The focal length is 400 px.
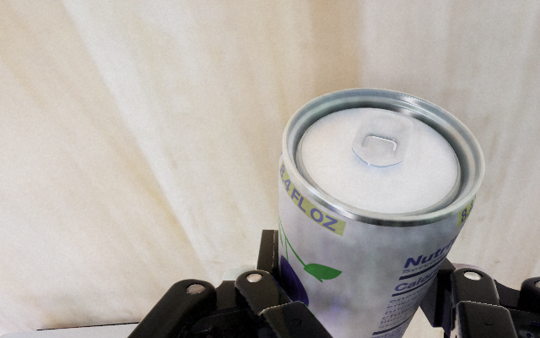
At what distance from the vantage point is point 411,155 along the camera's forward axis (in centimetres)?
10.4

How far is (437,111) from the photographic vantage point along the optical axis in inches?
4.50

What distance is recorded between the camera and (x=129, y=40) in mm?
147

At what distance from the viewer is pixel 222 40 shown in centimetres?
14.7

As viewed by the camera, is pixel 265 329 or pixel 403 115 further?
pixel 403 115

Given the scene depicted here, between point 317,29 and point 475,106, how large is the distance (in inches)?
3.06

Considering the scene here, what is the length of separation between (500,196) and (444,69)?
0.290 feet

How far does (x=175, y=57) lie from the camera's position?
0.152 meters

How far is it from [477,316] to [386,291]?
0.071ft

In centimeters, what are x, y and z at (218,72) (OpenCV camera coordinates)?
(-2.0, -3.8, 15.6)

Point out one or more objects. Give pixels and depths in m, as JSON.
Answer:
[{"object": "can", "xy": [377, 180], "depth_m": 0.098}]

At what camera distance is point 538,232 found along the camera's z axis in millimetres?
226

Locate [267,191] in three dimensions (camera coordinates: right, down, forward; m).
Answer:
(-0.001, 0.011, 0.201)

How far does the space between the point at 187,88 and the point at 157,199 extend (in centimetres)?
6.9

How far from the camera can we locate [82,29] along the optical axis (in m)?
0.144

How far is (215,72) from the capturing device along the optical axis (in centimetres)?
15.6

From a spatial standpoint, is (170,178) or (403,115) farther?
(170,178)

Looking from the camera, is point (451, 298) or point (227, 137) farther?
point (227, 137)
